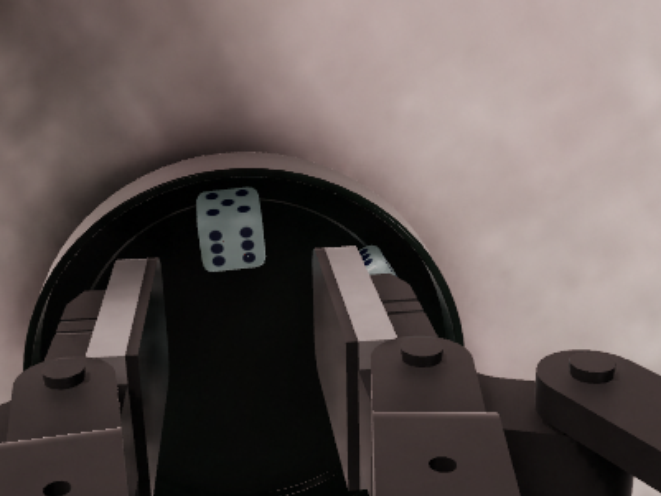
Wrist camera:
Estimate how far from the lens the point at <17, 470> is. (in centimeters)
8.7cm

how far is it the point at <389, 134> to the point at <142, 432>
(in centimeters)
8.2cm

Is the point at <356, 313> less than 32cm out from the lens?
yes

